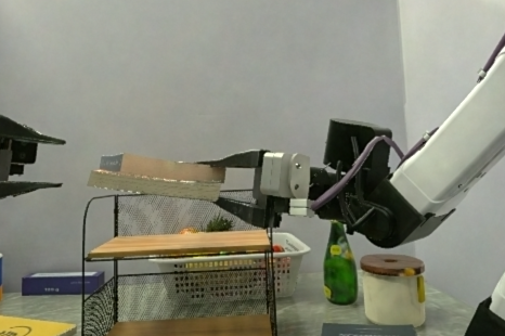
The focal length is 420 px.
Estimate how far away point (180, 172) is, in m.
0.503
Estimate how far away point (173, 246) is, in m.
0.680
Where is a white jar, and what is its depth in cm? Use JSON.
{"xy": [383, 310], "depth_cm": 74.2}
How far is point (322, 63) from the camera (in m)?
1.196
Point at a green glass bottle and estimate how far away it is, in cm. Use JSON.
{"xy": [347, 289], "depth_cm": 85.0}
